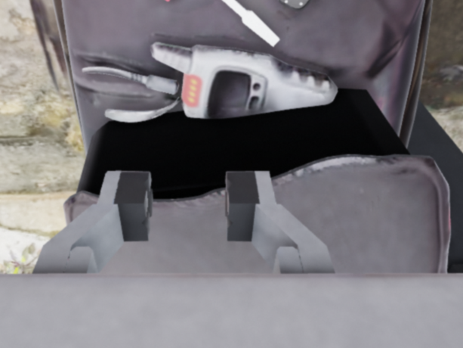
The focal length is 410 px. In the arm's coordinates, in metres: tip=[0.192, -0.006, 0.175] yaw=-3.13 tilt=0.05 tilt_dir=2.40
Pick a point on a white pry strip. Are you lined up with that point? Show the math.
White pry strip: pixel (248, 20)
Where the gripper would land: (185, 4)
Gap right in the picture: about 0.043 m
Gap up in the picture: about -0.009 m
Picture right, in the arm's axes = (cos(yaw), sin(yaw)) = (cos(-3.13), sin(-3.13)) = (-1.000, -0.012)
Picture up, in the arm's axes = (-sin(yaw), cos(yaw)) = (0.012, -1.000)
Move = gap right * picture right + gap up * picture up = 0.043 * (-1.000, -0.012) + (-0.009) * (0.012, -1.000) = (-0.043, 0.008) m
Goal = tip + move = (0.192, -0.006) + (-0.043, 0.008) = (0.149, 0.002) m
Distance to move = sqrt((-0.043)^2 + 0.008^2) = 0.044 m
Lined up (within 0.02 m)? 0.044 >= 0.02, so no
